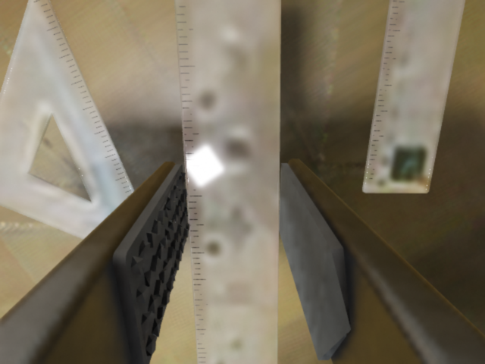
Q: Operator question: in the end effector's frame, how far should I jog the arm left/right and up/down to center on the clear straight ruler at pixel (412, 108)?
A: 7.3 centimetres right, 2.6 centimetres up
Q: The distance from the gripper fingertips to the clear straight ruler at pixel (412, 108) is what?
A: 8.3 centimetres
